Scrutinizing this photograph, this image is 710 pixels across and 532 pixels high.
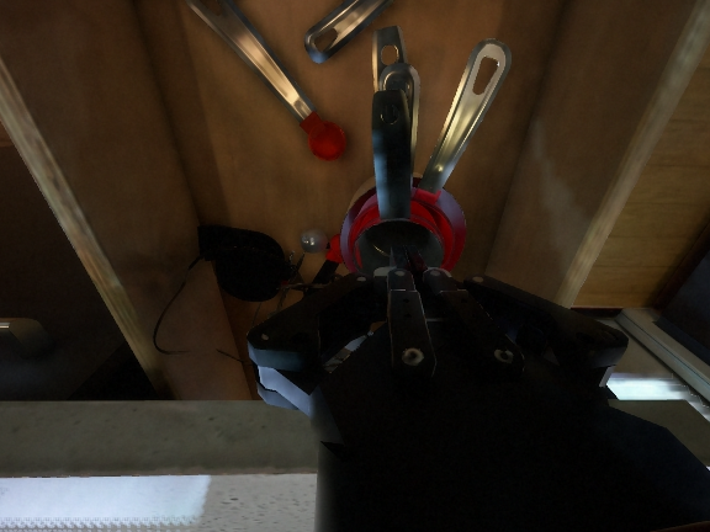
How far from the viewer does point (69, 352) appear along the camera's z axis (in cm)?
20.1

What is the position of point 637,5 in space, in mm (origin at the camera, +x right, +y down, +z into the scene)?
(121, -111, 109)

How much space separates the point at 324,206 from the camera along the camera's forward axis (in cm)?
21.7

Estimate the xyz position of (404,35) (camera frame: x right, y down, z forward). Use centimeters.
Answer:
(3.1, -13.6, 16.1)

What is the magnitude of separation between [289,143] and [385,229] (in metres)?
0.091

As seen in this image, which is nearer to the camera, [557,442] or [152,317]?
[557,442]

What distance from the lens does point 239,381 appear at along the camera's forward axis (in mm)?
309

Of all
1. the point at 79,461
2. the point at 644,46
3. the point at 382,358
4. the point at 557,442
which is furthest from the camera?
the point at 79,461

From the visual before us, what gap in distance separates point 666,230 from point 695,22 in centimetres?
145.9

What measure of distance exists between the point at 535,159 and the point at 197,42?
0.722ft

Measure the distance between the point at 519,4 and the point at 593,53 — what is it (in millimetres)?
54

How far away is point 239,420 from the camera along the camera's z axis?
145mm

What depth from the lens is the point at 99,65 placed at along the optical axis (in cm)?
14.2

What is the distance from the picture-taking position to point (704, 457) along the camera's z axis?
0.124 m

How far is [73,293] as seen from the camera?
0.259m

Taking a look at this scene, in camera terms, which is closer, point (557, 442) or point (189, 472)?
point (557, 442)

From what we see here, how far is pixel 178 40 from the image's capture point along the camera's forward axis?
0.168 metres
